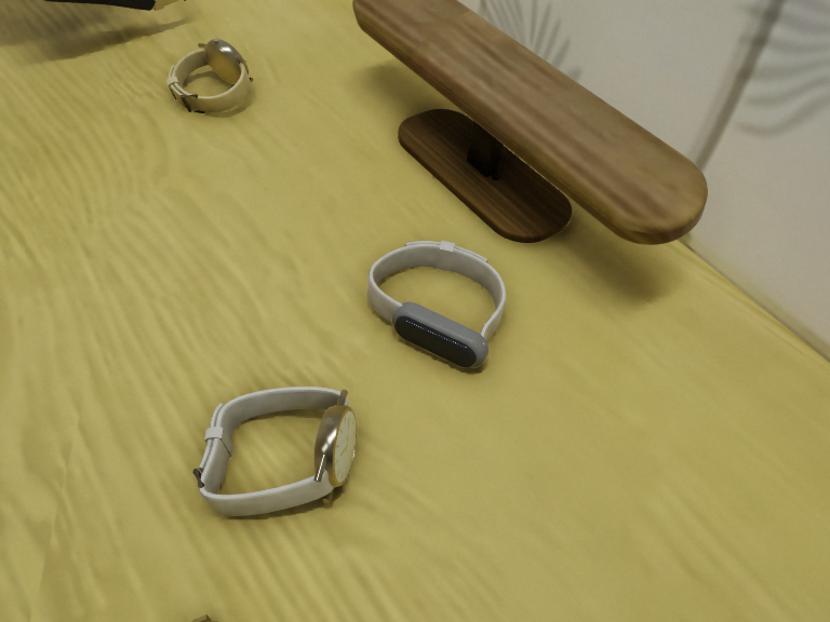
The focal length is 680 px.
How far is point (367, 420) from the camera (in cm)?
30.5
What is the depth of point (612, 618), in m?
0.258
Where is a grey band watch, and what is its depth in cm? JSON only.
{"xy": [416, 330], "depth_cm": 32.2}
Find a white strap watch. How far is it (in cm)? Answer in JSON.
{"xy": [214, 461], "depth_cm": 27.1}
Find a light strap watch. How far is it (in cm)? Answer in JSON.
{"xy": [228, 59], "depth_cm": 44.2}
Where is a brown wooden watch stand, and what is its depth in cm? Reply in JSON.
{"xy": [588, 137], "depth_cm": 34.1}
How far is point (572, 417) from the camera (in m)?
0.315
